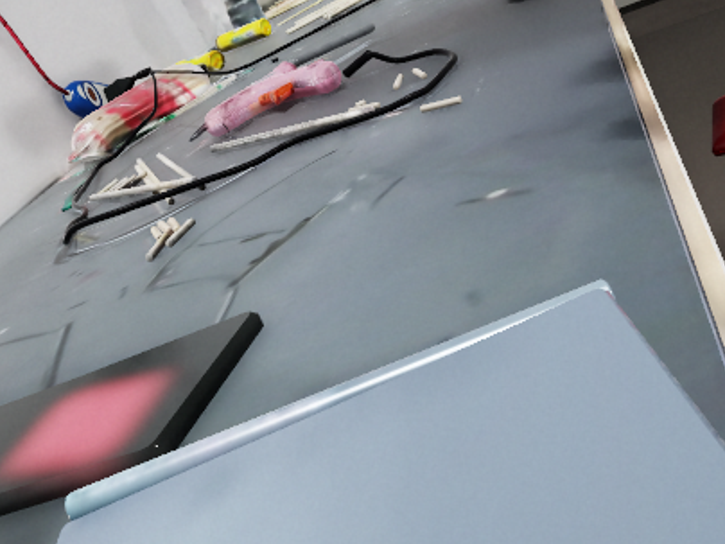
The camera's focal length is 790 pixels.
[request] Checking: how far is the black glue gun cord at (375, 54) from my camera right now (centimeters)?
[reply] around 66.1 cm
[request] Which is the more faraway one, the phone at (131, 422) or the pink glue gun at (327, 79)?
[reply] the pink glue gun
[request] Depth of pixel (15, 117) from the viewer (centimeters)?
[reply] around 84.3 cm
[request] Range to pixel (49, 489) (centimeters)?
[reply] around 27.4 cm
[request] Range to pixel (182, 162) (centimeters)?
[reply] around 68.4 cm
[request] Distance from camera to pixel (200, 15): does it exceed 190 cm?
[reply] no
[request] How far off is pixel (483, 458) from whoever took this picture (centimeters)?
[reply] around 12.7 cm
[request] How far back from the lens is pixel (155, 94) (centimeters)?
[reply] around 91.1 cm
